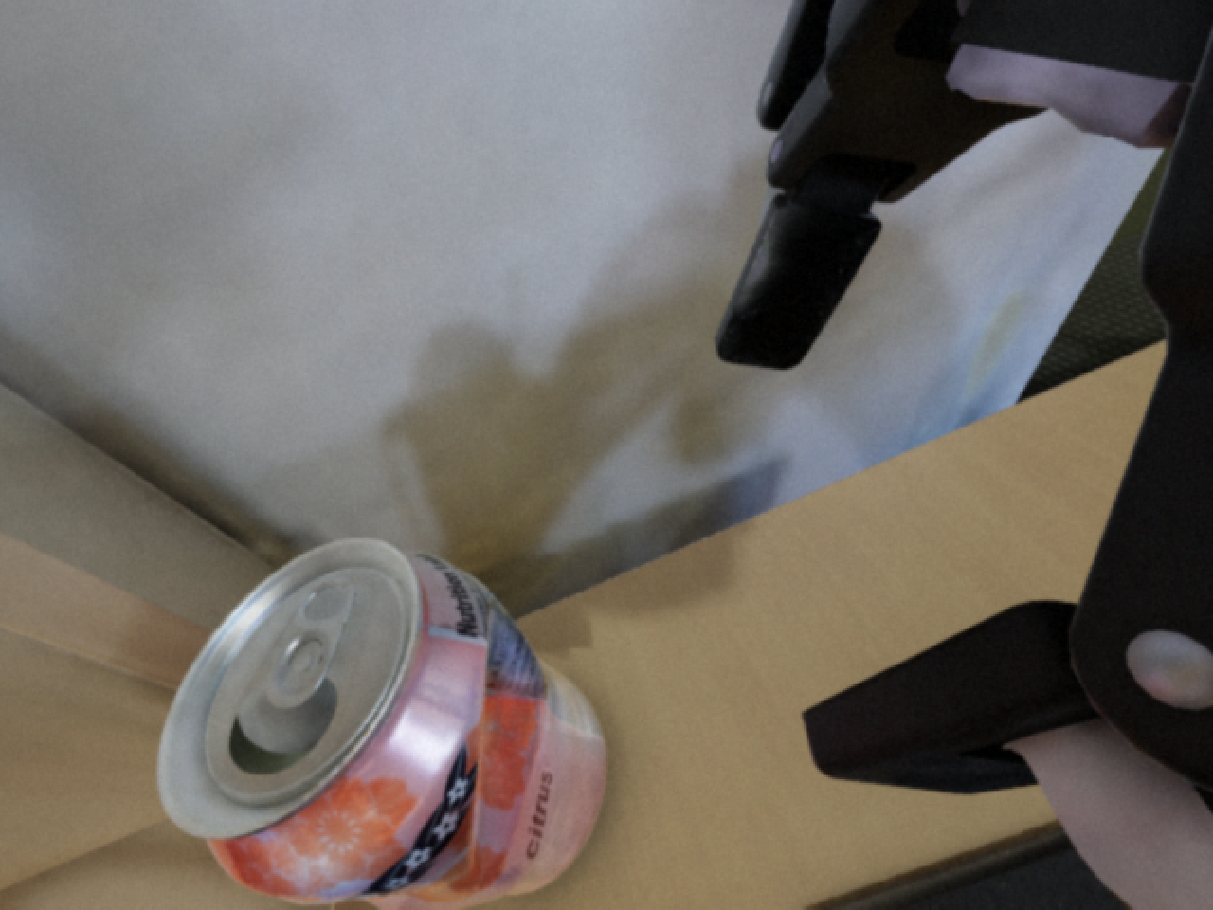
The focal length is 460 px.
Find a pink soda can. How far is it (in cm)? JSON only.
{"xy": [311, 713], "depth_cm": 9.0}
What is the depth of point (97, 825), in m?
0.16
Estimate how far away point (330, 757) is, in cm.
7.6
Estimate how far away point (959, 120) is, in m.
0.07
